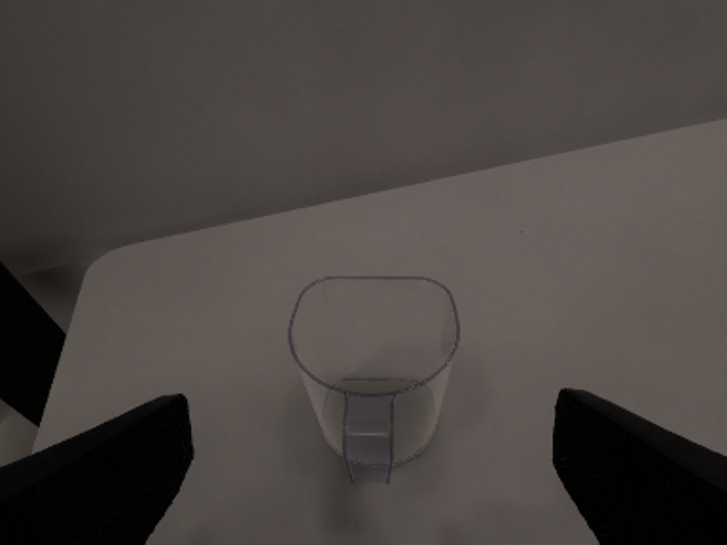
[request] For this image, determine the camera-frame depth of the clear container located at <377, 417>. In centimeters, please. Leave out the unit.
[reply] 12.7
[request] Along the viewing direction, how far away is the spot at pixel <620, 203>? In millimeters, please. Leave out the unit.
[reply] 353
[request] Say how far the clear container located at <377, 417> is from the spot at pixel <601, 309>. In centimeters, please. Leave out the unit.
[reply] 20.8
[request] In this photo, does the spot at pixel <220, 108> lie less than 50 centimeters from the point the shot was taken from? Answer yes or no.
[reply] Yes
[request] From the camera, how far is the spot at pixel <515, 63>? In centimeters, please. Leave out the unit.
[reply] 35.6
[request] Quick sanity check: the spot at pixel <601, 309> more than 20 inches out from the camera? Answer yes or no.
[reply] No
